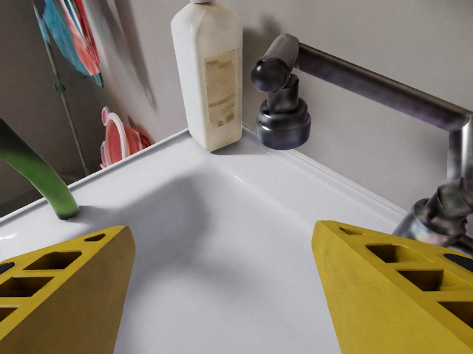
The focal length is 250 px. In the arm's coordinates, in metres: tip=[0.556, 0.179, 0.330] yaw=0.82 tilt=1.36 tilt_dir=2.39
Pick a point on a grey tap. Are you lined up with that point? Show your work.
Grey tap: at (471, 175)
Where the gripper would land if lowered vertically: below the picture
Offset right in the picture ≈ 0.199 m
Offset up in the picture ≈ 0.093 m
Picture right, in the arm's axes = (cos(yaw), sin(yaw)) = (cos(0.82), sin(0.82)) = (0.682, 0.731)
Picture up, in the arm's axes = (-sin(yaw), cos(yaw)) = (-0.731, 0.682)
Move = offset right * picture right + offset up * picture up = 0.199 * (0.682, 0.731) + 0.093 * (-0.731, 0.682) = (0.068, 0.209) m
Target = tip + move = (0.556, 0.179) + (0.068, 0.209) = (0.624, 0.388) m
Distance to move = sqrt(0.068^2 + 0.209^2) = 0.220 m
Lined up (within 0.02 m)? 0.220 >= 0.02, so no
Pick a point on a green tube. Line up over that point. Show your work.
Green tube: at (54, 192)
Where the gripper would land if lowered vertically: below the picture
Offset right in the picture ≈ -0.232 m
Offset up in the picture ≈ 0.176 m
Picture right, in the arm's axes = (cos(yaw), sin(yaw)) = (cos(0.82), sin(0.82)) = (0.682, 0.731)
Picture up, in the arm's axes = (-sin(yaw), cos(yaw)) = (-0.731, 0.682)
Move = offset right * picture right + offset up * picture up = -0.232 * (0.682, 0.731) + 0.176 * (-0.731, 0.682) = (-0.287, -0.050) m
Target = tip + move = (0.556, 0.179) + (-0.287, -0.050) = (0.269, 0.129) m
Distance to move = sqrt((-0.287)^2 + (-0.050)^2) = 0.291 m
Lined up to begin with (within 0.02 m)? 0.291 >= 0.02, so no
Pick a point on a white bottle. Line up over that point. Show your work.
White bottle: at (214, 45)
Where the gripper would land if lowered vertically: below the picture
Offset right in the picture ≈ -0.004 m
Offset up in the picture ≈ 0.315 m
Picture right, in the arm's axes = (cos(yaw), sin(yaw)) = (cos(0.82), sin(0.82)) = (0.682, 0.731)
Picture up, in the arm's axes = (-sin(yaw), cos(yaw)) = (-0.731, 0.682)
Move = offset right * picture right + offset up * picture up = -0.004 * (0.682, 0.731) + 0.315 * (-0.731, 0.682) = (-0.233, 0.212) m
Target = tip + move = (0.556, 0.179) + (-0.233, 0.212) = (0.323, 0.391) m
Distance to move = sqrt((-0.233)^2 + 0.212^2) = 0.315 m
Lined up to begin with (within 0.02 m)? 0.315 >= 0.02, so no
